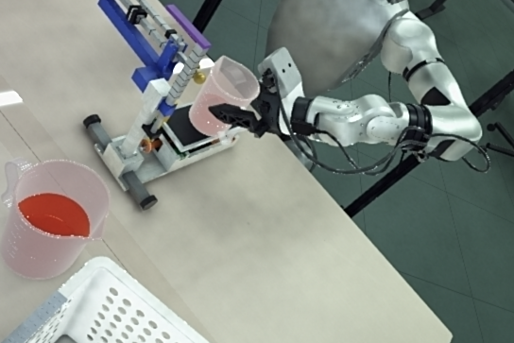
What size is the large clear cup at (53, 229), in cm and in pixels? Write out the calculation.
Actual size ≈ 13.8 cm
Edge pixels: (51, 277), (58, 159)
Size in the image = √((58 − 51)² + (277 − 159)²) = 118 px
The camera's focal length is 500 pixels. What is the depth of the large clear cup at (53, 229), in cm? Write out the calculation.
Depth = focal length × actual size ÷ size in the image = 500 × 13.8 ÷ 118 = 58.5 cm
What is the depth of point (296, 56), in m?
0.940
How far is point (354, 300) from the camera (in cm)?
80.6
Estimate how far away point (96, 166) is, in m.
0.690
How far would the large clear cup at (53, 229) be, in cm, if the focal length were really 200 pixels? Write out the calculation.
Depth = focal length × actual size ÷ size in the image = 200 × 13.8 ÷ 118 = 23.4 cm
